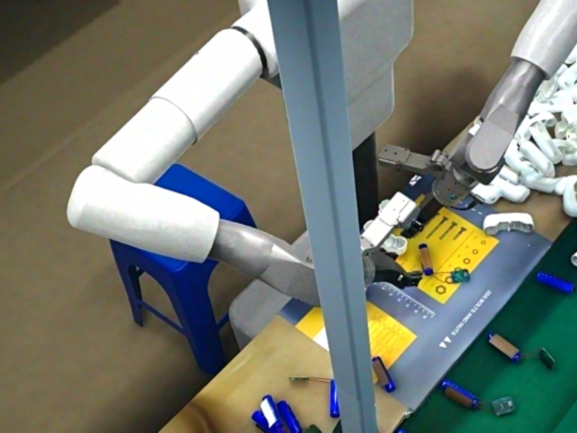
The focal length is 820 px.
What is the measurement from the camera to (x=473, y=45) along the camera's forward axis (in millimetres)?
3061

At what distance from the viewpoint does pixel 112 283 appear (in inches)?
101.99

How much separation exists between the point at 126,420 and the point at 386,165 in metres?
1.24

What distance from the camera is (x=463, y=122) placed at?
9.274 feet

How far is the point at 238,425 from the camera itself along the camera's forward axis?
1.43 meters

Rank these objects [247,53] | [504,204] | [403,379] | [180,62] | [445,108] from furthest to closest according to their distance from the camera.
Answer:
[180,62], [445,108], [504,204], [403,379], [247,53]

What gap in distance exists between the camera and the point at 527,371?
1432 millimetres

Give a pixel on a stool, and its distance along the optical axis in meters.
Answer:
(187, 295), 2.090 meters

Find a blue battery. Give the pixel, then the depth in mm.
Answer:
[458,394], 1401 mm

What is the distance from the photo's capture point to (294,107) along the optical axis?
0.74 meters

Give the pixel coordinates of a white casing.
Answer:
(512, 220)

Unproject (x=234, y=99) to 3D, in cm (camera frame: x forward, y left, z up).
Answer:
(120.6, 7.9, 17.2)

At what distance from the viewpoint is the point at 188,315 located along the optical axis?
2.15m

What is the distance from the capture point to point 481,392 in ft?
4.66

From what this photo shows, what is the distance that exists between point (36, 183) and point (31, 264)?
0.35 meters

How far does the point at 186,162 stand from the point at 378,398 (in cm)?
161.2

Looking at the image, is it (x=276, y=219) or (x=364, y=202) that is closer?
(x=364, y=202)

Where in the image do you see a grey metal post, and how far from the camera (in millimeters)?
(333, 253), 887 millimeters

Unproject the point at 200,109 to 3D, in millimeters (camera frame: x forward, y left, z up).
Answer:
(1151, 123, 150)

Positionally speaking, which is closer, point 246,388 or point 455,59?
point 246,388

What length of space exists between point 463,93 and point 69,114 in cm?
146.5
